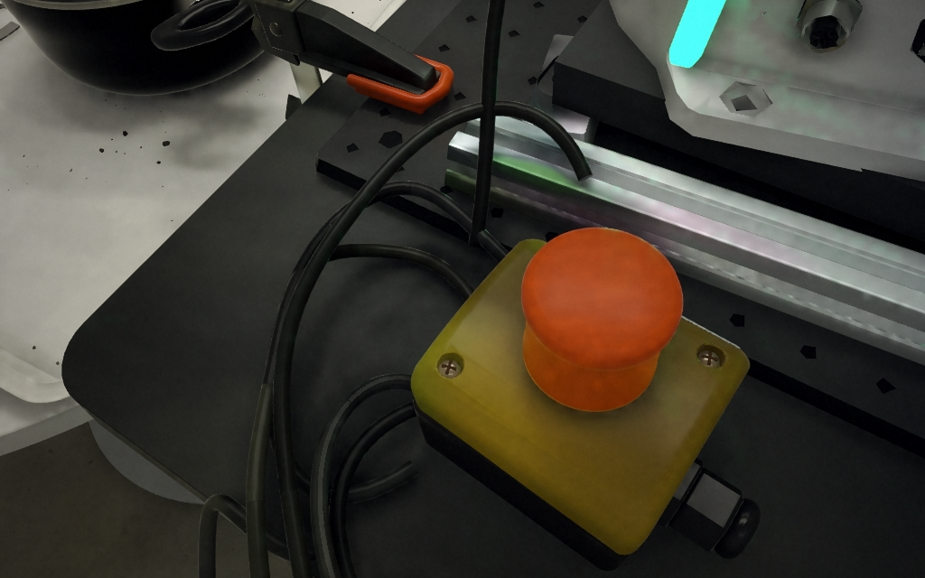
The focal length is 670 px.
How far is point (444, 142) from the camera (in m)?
0.30
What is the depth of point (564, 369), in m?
0.16
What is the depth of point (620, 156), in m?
0.26
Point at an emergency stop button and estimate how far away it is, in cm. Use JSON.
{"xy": [591, 275], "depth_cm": 15.8}
